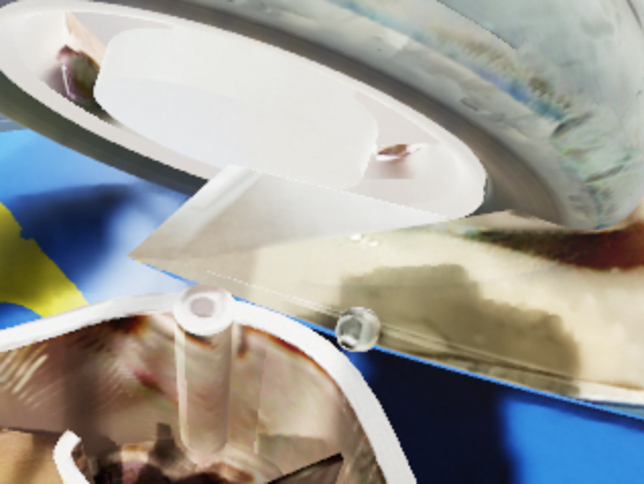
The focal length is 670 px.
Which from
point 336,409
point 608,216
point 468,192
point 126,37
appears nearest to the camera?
point 336,409

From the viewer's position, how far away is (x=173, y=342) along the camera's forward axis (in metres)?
0.159

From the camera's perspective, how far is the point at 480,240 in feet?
0.951

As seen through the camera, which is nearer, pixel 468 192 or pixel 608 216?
pixel 608 216

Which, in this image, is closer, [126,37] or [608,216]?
[608,216]

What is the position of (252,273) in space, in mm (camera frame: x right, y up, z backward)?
(-30, -14, -288)

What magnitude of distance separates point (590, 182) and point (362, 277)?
4.05 inches

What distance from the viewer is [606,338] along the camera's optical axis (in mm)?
265

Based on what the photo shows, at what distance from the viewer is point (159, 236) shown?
0.309 metres

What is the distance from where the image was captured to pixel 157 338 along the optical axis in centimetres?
15.7

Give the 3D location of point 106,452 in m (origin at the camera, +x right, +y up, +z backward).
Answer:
(-0.062, -0.063, -0.184)

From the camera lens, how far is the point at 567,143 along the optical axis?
0.210m

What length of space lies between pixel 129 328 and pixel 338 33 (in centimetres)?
9.5

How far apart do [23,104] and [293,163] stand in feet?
0.616

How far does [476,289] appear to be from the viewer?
0.915ft

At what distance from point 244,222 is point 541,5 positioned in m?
0.183

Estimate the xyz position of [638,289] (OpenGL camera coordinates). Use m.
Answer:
(0.140, -0.022, -0.273)

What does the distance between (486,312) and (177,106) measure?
0.174 meters

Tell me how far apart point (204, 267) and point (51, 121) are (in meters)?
0.211

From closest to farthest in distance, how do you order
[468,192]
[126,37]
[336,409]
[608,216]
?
[336,409], [608,216], [126,37], [468,192]

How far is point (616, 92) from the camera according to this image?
7.90 inches

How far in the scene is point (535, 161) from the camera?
0.224 metres
